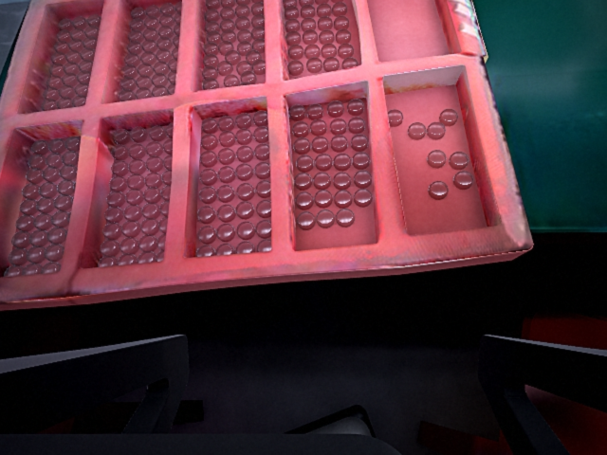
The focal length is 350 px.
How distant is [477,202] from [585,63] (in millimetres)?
167

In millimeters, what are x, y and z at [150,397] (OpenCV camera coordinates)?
(-40, 45, 95)

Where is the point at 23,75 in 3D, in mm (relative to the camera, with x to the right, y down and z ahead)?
(-255, -139, 334)

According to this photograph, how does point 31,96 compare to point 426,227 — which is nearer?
point 426,227

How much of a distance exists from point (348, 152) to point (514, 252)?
0.142 m

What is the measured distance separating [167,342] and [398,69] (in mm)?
266

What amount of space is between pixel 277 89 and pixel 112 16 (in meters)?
0.192

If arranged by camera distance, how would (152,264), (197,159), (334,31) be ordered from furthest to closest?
(334,31) > (197,159) > (152,264)

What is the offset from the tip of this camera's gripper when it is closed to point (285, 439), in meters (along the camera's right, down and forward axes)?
(-0.011, -0.021, -0.079)

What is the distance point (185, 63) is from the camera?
31.8 centimetres

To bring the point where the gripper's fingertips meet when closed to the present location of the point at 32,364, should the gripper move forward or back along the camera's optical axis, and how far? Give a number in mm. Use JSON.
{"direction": "back", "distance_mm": 53}

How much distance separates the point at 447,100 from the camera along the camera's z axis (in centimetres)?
29.3

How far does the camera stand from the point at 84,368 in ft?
0.211

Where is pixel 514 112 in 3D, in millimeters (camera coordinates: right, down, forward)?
(175, -96, 288)

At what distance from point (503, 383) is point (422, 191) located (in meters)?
0.194

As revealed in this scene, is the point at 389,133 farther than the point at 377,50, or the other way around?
the point at 377,50

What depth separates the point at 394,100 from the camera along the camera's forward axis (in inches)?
11.80

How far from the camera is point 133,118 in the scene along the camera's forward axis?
1.018 ft

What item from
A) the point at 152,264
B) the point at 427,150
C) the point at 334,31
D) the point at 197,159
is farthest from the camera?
the point at 334,31

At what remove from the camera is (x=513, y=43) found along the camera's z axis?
0.310 m

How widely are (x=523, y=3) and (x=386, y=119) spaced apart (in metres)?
0.198

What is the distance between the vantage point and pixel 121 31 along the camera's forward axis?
353mm

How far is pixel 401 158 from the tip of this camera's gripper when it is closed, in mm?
208

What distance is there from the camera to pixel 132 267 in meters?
0.258

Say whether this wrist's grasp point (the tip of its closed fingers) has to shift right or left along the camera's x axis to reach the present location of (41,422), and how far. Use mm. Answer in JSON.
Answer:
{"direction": "left", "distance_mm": 49}

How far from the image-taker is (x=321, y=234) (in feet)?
0.887
